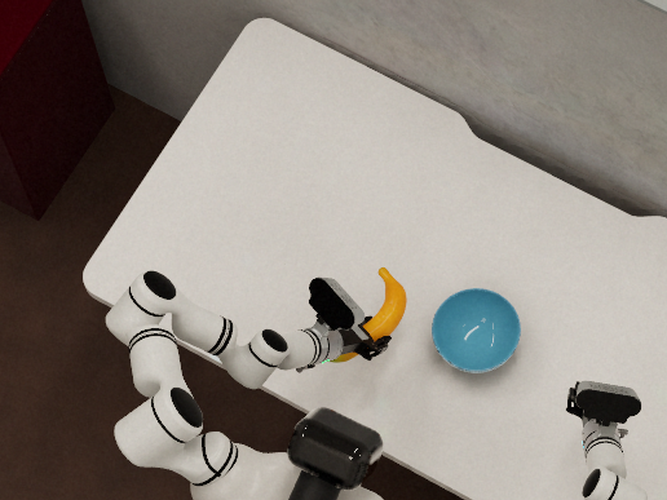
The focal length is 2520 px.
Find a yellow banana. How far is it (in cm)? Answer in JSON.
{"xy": [376, 328], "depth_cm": 409.6}
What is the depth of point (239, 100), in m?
4.406
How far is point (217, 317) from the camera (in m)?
3.781
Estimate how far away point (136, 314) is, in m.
3.713
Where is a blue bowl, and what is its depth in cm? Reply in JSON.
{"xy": [476, 321], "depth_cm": 422.5}
